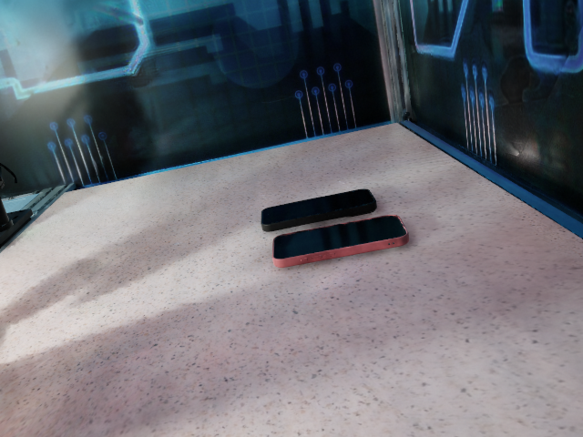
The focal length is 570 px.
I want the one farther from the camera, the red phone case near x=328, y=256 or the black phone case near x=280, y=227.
black phone case
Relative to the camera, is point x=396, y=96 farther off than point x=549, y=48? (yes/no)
yes
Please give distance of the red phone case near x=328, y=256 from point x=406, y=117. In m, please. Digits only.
0.693
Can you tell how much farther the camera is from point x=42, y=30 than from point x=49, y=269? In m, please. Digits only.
0.385
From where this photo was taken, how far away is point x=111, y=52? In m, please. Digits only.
1.162
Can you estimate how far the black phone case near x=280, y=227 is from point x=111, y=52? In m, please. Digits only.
0.666
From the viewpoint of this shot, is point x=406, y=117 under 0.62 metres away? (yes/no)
no
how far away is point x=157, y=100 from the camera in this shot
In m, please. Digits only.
1.200
